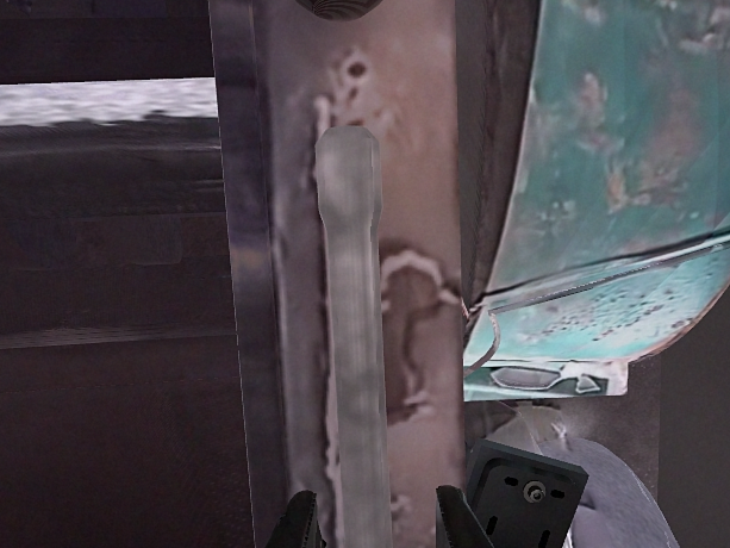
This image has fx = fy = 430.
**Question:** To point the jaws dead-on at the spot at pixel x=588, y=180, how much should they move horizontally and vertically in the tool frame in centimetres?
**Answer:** 11 cm right, 4 cm up

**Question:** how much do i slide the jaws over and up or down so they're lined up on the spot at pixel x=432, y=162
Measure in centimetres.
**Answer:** 2 cm right, 6 cm up

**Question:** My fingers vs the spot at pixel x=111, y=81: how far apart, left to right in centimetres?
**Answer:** 12 cm left

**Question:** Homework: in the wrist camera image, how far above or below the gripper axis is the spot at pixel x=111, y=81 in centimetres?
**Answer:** 8 cm up

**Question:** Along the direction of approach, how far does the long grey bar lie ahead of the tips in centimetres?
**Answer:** approximately 1 cm

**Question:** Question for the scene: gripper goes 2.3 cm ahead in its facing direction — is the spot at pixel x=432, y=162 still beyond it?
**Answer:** yes

